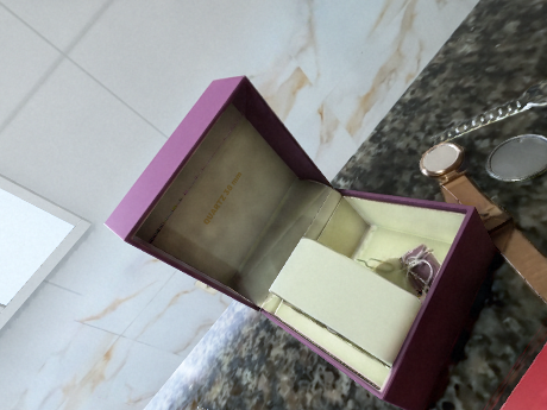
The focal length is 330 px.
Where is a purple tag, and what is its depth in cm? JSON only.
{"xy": [419, 263], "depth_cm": 22.0}
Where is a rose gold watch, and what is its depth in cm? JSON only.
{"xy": [528, 269], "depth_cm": 18.5}
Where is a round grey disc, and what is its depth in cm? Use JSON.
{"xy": [522, 164], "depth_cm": 22.1}
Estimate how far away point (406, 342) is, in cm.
15.9
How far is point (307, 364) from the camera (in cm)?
24.4
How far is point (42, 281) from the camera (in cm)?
118.7
